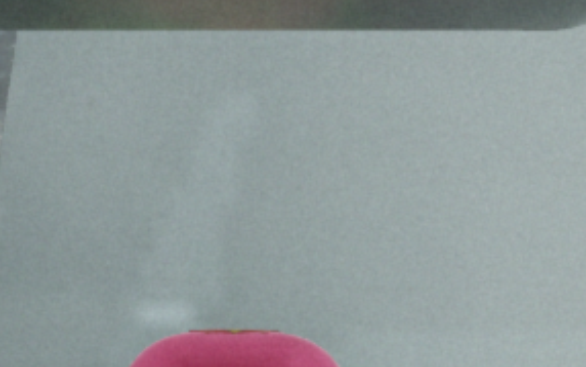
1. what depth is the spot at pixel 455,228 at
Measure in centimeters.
Around 20.1cm.
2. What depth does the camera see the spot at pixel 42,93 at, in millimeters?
Close to 214mm.
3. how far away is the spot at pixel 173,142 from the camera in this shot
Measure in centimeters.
Estimated at 20.9cm.
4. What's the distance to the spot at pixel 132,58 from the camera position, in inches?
I'd estimate 8.6in.
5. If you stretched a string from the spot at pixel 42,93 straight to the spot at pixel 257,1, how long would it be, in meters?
About 0.199m, straight-line.
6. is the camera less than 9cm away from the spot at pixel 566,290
no
